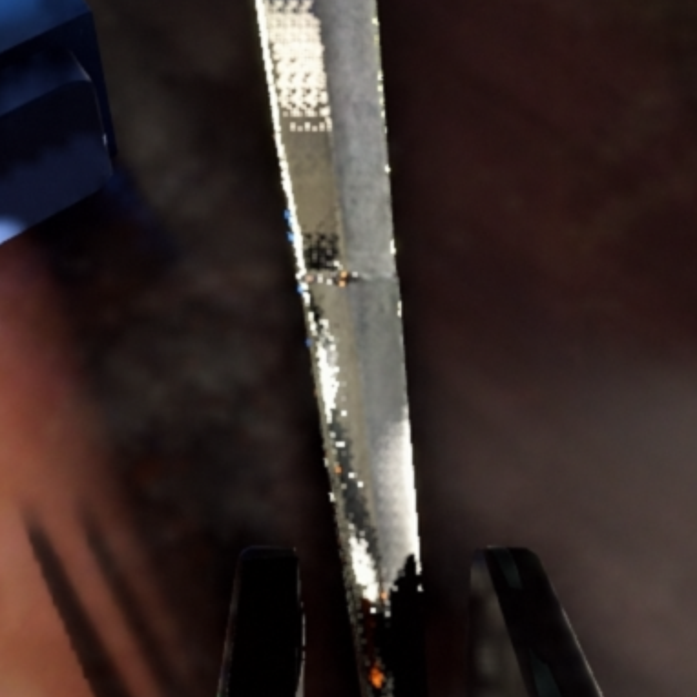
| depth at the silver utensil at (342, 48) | 4.3 inches. |
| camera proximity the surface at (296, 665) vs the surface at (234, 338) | The surface at (296, 665). |
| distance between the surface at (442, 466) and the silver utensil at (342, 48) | 2.4 inches. |
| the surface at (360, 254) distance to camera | 4.0 inches. |
